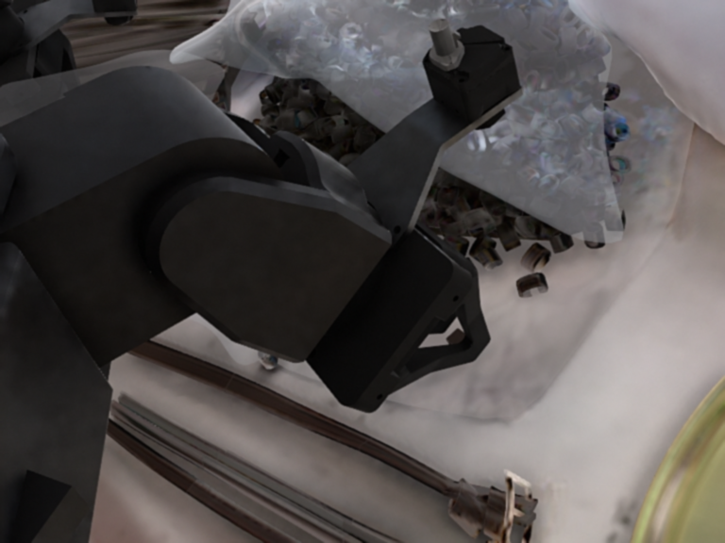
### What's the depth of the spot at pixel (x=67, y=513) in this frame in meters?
0.177

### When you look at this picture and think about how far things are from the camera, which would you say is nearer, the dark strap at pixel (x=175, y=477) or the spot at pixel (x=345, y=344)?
spot at pixel (x=345, y=344)

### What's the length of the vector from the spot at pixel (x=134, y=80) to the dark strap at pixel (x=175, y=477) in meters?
0.223

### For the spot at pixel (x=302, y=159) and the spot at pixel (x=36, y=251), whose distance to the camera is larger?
spot at pixel (x=302, y=159)

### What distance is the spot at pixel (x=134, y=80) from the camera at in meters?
0.254

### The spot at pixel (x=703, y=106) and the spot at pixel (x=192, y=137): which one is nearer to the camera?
spot at pixel (x=192, y=137)

